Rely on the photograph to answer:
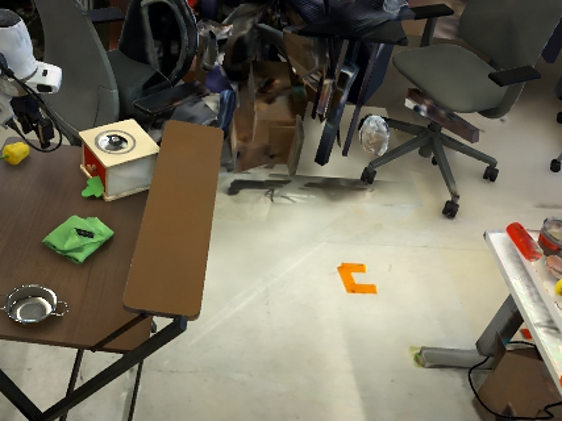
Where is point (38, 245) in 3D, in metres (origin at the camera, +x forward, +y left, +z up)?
(1.573, 0.540, -0.078)

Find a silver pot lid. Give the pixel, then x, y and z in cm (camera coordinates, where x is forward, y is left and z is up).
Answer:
(117, 144), at (170.9, 39.6, 16.1)

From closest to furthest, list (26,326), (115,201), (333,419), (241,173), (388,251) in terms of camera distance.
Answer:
(26,326)
(115,201)
(333,419)
(388,251)
(241,173)

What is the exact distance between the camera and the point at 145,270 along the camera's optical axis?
4.599 feet

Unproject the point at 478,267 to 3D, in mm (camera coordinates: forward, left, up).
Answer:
(2839, -804, -233)

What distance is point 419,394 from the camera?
232.5 cm

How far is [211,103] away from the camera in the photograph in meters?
3.26

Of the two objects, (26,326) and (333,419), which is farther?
(333,419)

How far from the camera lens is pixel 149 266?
1412 mm

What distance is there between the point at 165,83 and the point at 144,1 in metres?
0.26

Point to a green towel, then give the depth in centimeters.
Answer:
(88,234), 158.0 centimeters

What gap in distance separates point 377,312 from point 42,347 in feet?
3.79

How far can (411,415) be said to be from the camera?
7.409ft

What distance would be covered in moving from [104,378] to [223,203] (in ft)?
4.88

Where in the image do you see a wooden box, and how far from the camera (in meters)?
(128, 166), 1.695 meters

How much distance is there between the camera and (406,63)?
294.3 cm

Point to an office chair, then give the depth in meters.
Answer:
(436,74), 2.907 meters

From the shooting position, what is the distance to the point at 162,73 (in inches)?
93.55

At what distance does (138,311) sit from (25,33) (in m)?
0.62

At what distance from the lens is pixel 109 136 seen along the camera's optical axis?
1729 mm

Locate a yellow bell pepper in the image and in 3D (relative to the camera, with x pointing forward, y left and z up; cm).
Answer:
(19, 148), at (174.6, 64.8, 15.5)
